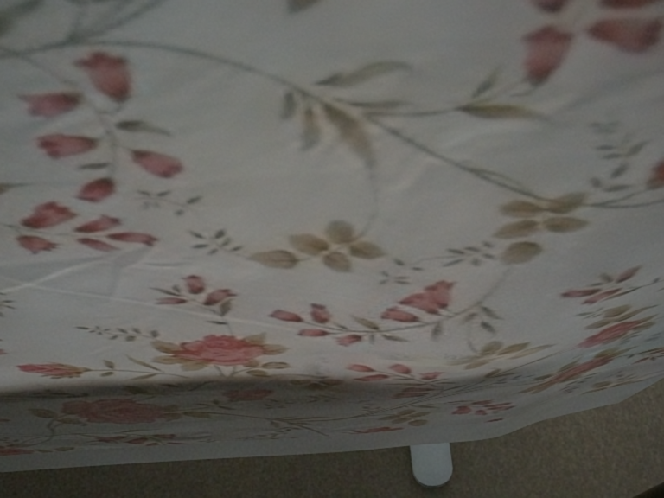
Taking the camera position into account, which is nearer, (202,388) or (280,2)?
(280,2)

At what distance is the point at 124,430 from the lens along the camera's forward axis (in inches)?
27.17

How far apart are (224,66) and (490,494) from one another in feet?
3.99

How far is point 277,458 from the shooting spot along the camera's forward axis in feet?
4.53

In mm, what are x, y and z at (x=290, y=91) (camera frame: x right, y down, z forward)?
(-16, -61, 285)

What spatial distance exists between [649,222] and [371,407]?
343 mm

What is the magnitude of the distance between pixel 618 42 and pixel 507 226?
12.1cm

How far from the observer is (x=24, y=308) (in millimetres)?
436

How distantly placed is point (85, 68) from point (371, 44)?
0.342 feet

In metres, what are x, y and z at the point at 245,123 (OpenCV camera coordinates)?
(-0.036, -0.051, 0.301)

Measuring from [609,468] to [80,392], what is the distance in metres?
1.06

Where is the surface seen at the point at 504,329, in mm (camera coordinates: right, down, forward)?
(109, 51, 464)

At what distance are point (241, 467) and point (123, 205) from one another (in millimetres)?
1118

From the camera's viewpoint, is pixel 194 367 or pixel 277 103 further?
pixel 194 367

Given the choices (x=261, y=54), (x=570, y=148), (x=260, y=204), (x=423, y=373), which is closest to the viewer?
(x=261, y=54)

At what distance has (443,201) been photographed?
34.8cm

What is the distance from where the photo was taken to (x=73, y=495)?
1.37 m

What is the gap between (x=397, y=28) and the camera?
0.26m

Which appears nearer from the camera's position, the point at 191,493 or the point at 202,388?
the point at 202,388

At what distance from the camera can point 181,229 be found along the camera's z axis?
0.37m

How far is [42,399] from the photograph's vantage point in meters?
0.59

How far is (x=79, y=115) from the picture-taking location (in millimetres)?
290

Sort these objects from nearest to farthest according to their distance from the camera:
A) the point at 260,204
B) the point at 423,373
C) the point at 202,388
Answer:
the point at 260,204 < the point at 423,373 < the point at 202,388
